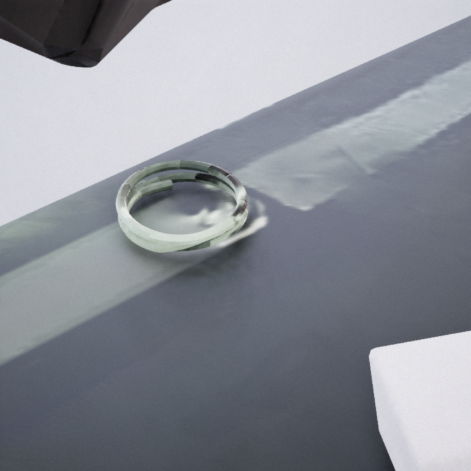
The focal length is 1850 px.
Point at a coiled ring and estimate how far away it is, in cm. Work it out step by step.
Location: (222, 181)
Opposite edges: (116, 210), (247, 200)
Span in pixels = sqrt((247 - 116)^2 + (210 - 200)^2) = 131 px
Physical span: about 4.2 cm
Distance = focal length * physical span / span in pixels = 1850 * 4.2 / 131 = 59.3 cm
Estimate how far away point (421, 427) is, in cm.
36.8
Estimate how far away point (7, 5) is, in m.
0.27
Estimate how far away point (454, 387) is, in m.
0.38
